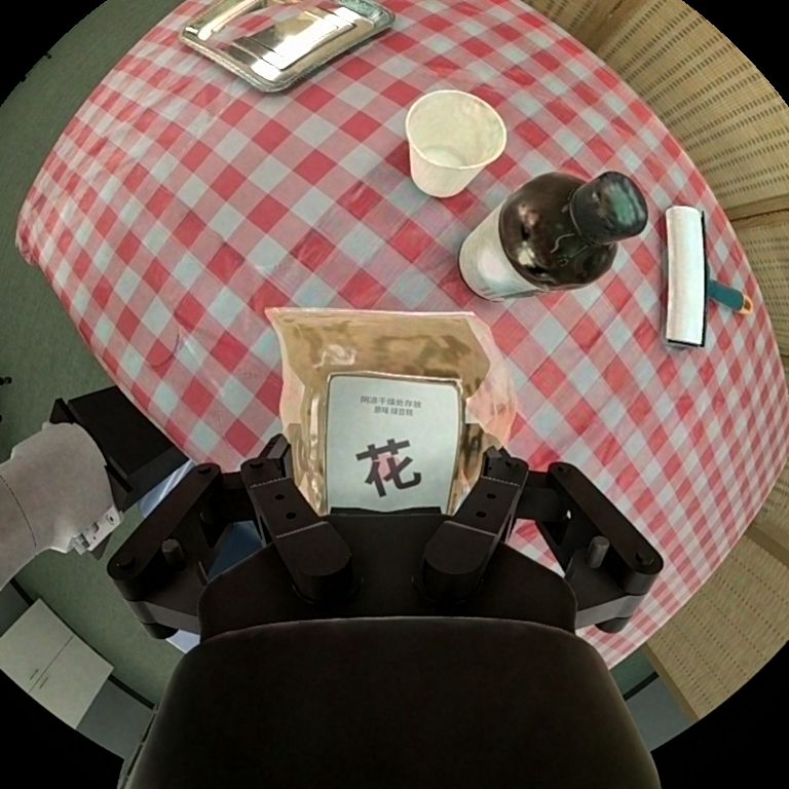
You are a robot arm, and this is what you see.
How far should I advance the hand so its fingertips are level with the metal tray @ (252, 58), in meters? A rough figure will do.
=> 0.19 meters
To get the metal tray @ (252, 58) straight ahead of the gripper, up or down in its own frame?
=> up
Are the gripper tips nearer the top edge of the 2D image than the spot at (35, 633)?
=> yes
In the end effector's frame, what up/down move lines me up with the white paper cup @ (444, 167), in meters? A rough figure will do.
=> up 0.16 meters
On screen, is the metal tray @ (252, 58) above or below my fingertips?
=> above
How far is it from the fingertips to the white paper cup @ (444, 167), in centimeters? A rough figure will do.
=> 18 centimeters
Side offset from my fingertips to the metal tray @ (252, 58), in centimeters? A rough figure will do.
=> left 15 centimeters
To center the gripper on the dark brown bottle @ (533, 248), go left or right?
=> right
